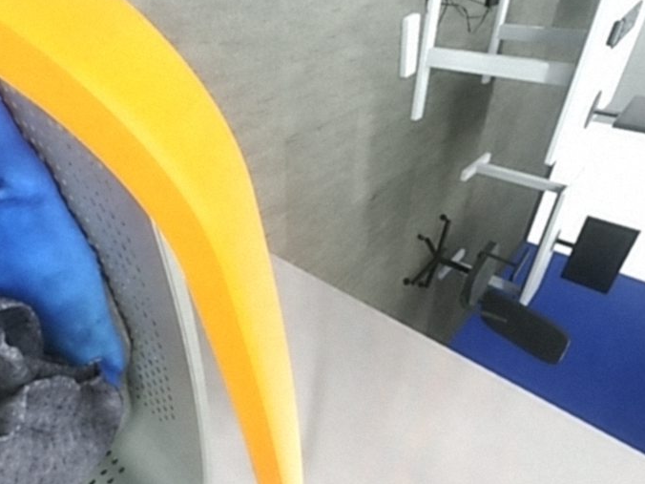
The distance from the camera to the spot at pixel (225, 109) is 135.0 centimeters.
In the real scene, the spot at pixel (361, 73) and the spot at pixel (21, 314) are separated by 185.5 centimeters, point to point.
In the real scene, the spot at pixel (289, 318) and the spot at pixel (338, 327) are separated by 4.5 centimeters, point to point.
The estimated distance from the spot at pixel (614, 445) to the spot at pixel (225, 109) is 133.9 centimeters.
